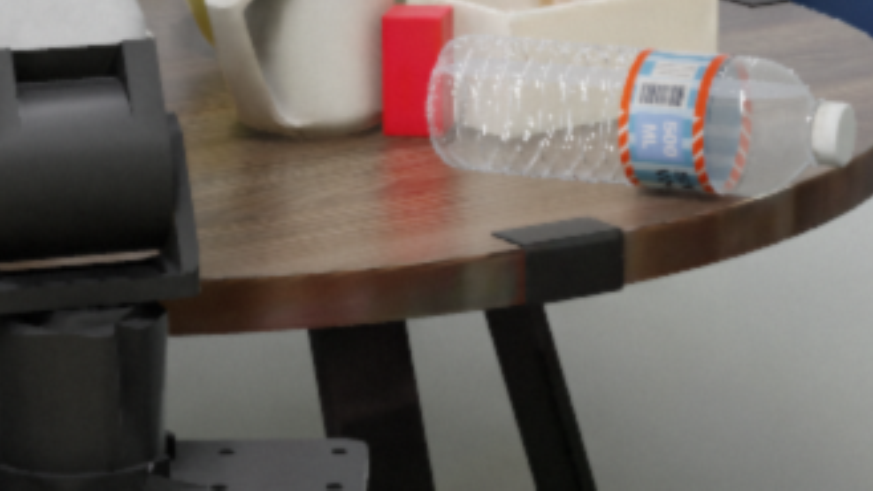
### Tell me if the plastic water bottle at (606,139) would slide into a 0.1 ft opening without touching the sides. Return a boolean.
False

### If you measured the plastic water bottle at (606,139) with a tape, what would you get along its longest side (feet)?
0.6 ft.

